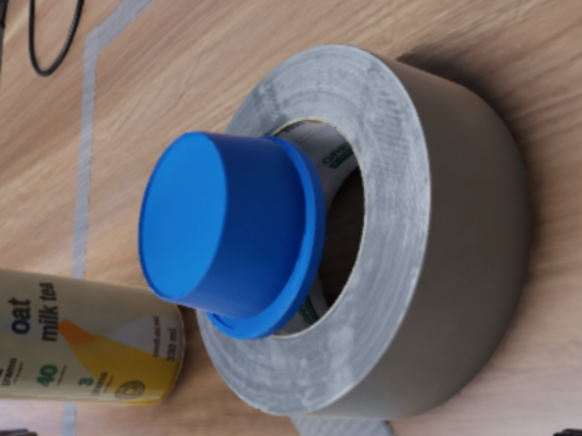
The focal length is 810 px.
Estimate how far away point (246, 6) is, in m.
0.43
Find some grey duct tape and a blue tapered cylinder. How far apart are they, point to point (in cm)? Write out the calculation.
Grey duct tape: at (373, 117), depth ~ 26.5 cm
Blue tapered cylinder: at (189, 217), depth ~ 28.7 cm
Offset across the image ~ 6.9 cm
Depth offset = 28.7 - 26.5 = 2.2 cm
Total distance = sqrt(offset across the image**2 + depth offset**2) = sqrt(6.9**2 + 2.2**2) = 7.2 cm
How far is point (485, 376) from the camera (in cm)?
27.2
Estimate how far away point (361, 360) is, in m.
0.25
